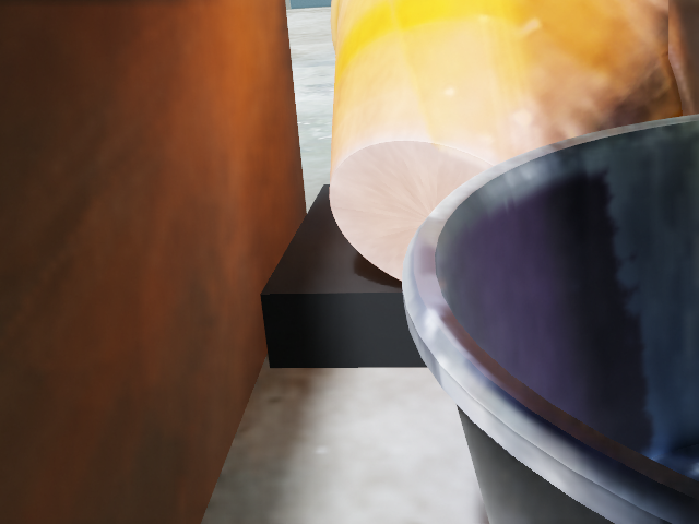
the camera and point x=461, y=308 less than 0.4 metres apart?
A) Yes B) No

A

the camera and point x=39, y=423 less than 0.1 metres apart?
A) No B) Yes

A

the camera and point x=243, y=14 less than 0.6 metres apart?
A) Yes B) No

A

the camera and point x=356, y=70 less than 0.2 metres apart?
A) Yes B) No

B

the camera and point x=260, y=49 less than 0.82 metres apart?
A) Yes B) No

A

the camera and point x=543, y=159 less than 0.41 metres apart?
A) No B) Yes

B

In this picture, how far from the camera is point x=525, y=421?
A) 0.141 metres B) 0.404 metres C) 0.684 metres D) 0.238 metres

A

